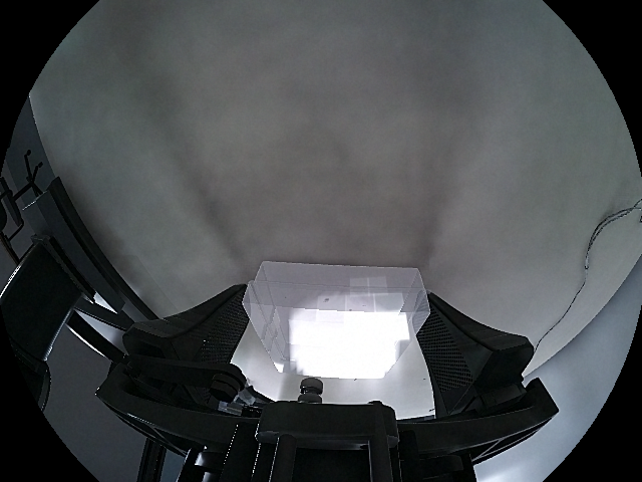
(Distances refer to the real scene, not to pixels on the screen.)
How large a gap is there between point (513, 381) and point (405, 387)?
0.307 m

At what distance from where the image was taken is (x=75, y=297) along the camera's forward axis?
11.3cm

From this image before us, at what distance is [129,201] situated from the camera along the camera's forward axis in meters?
0.103

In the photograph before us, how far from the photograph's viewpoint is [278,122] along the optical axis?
0.075 m

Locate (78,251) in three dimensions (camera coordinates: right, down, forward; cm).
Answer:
(-21.1, 0.9, 11.4)

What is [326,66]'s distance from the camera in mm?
61

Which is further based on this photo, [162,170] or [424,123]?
[162,170]

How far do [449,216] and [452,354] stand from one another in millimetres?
62

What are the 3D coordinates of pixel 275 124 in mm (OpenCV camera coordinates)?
(-17, -44, 76)

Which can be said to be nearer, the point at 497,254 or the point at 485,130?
the point at 485,130

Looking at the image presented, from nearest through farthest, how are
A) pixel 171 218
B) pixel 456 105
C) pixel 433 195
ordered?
pixel 456 105 < pixel 433 195 < pixel 171 218

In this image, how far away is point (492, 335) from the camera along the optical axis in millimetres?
60

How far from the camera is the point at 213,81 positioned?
6.4cm

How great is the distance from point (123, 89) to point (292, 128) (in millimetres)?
91

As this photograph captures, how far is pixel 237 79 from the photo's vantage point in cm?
6.4

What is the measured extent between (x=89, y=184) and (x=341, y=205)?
6.87 inches

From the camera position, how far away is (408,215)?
0.317 feet

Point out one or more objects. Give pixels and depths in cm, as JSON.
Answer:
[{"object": "clear case", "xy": [356, 331], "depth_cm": 10.7}]
